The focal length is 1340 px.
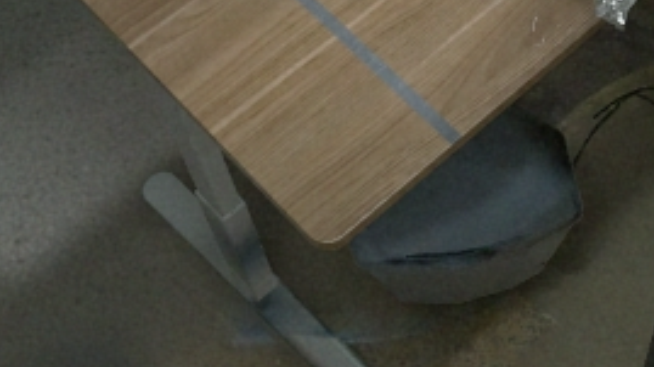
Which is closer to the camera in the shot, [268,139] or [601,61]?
[268,139]

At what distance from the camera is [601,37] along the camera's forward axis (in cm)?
271.0

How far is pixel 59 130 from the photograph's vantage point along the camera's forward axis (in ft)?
9.046

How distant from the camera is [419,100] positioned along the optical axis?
1.694m

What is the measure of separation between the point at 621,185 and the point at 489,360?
17.14 inches

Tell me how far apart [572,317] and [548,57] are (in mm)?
871

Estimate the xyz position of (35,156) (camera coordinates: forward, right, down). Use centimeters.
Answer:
(273.5, -58.9, -5.5)

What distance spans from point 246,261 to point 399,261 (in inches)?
11.69

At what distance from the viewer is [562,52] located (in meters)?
1.705

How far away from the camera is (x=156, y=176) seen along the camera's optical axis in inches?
104.27

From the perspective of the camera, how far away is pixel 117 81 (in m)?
2.794

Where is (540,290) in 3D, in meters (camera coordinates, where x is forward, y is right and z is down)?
(2.482, 0.398, 0.199)

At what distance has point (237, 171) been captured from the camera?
2667mm

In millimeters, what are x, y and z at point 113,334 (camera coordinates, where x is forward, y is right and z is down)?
(2543, -400, 282)

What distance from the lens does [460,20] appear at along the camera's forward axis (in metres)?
1.740

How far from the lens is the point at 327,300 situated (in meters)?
2.523

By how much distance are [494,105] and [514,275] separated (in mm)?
769

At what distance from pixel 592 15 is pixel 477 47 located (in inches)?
6.14

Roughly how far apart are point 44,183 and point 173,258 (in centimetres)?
32.3
